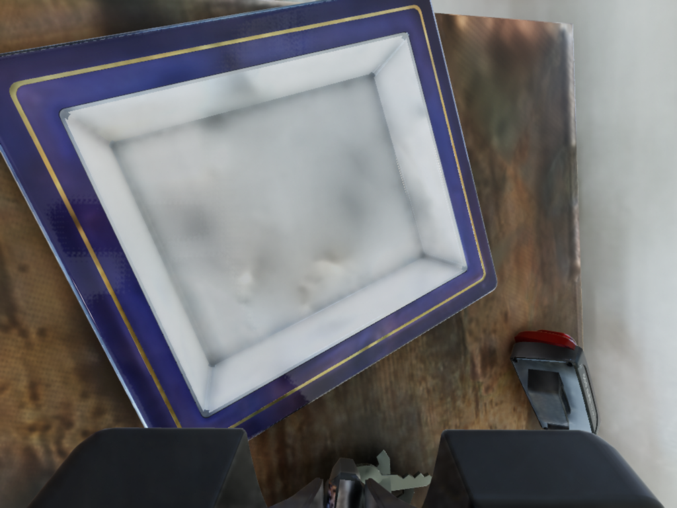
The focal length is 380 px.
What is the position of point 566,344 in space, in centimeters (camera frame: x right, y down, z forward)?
(12.4, 5.0, 20.9)

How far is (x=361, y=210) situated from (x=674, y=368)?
0.688ft

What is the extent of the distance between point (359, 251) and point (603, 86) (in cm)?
18.5

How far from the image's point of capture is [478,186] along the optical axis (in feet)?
0.699

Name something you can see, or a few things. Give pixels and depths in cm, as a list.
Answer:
- tray (192,231): 14.6 cm

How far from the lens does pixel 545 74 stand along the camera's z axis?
0.749ft

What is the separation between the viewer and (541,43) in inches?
8.85

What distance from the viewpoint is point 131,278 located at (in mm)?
120

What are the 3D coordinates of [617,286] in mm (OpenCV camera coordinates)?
(177, 21, 243)

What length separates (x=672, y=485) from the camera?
0.777 ft

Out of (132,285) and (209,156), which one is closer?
(132,285)

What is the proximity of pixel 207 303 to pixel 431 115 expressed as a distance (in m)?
0.122

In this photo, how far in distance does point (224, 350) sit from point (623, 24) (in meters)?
0.270

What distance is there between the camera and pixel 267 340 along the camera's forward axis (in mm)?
160

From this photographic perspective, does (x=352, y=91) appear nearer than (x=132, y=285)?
No

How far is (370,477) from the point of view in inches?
7.24

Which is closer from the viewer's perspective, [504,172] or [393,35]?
[393,35]

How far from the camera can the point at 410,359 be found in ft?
0.665
